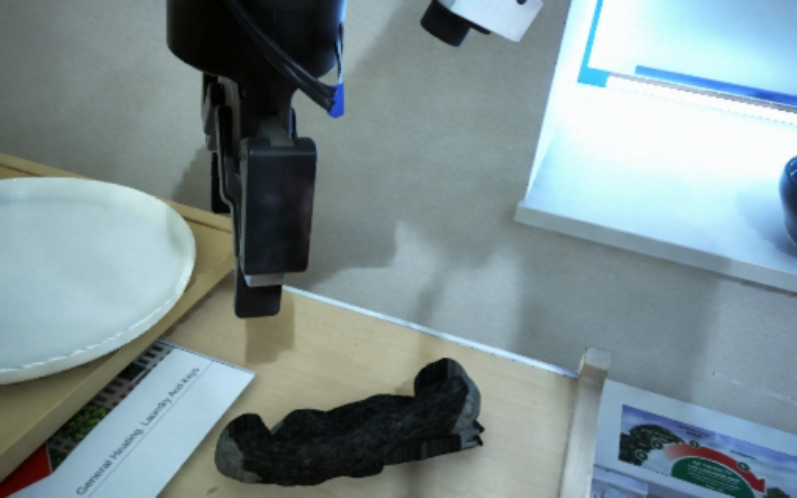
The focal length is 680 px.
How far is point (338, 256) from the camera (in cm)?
72.5
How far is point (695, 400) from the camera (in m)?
0.66
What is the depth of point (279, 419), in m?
0.47
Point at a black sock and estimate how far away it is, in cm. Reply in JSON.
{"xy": [323, 450], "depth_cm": 37.8}
